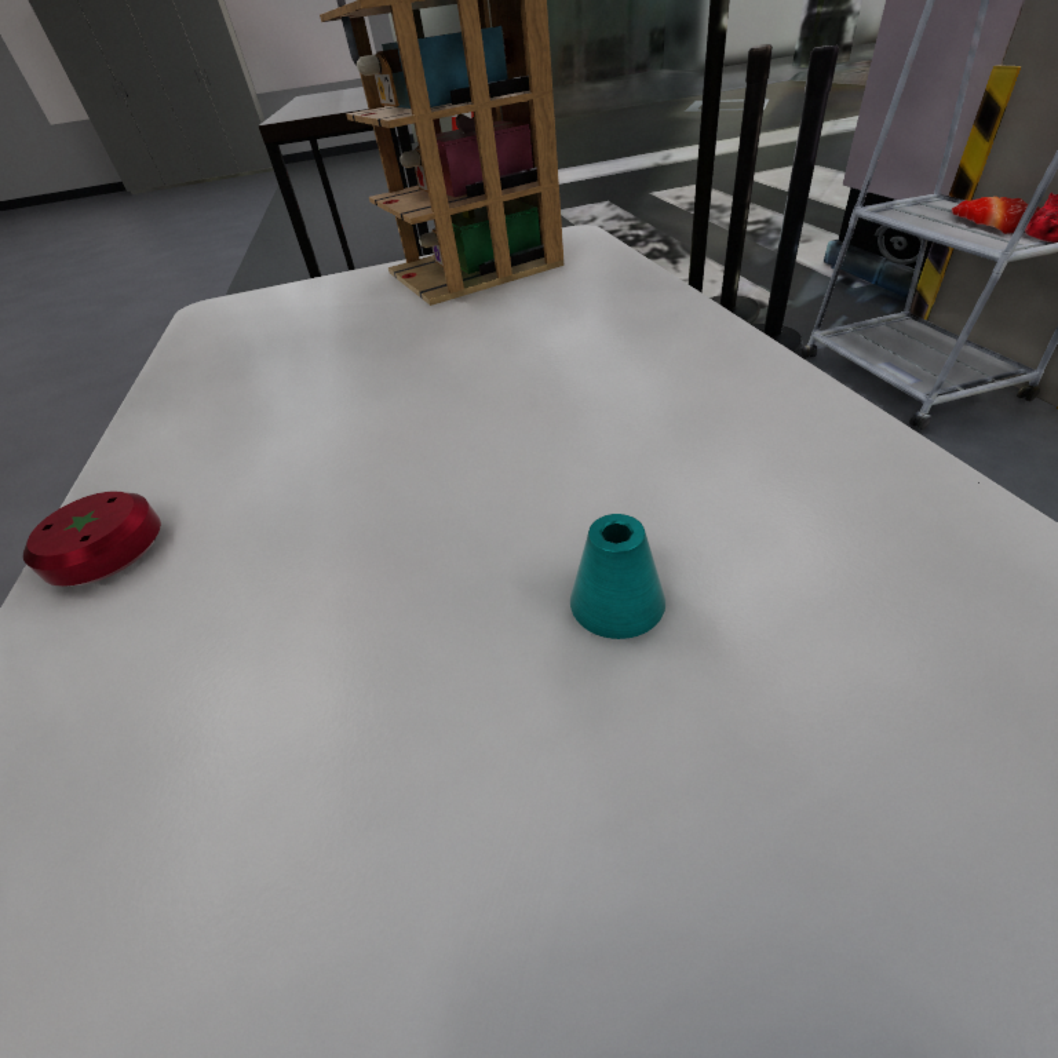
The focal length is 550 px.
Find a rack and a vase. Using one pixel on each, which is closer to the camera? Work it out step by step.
Rack: at (926, 215), depth ≈ 165.5 cm
Vase: at (617, 605), depth ≈ 26.4 cm
Compare the depths: 26.4 < 165.5
Closer: vase
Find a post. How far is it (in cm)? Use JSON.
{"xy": [754, 102], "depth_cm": 191.8}
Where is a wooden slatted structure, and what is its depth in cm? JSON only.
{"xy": [525, 88], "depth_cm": 59.0}
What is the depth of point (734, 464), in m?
0.366
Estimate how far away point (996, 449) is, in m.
1.554
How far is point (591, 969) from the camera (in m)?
0.182
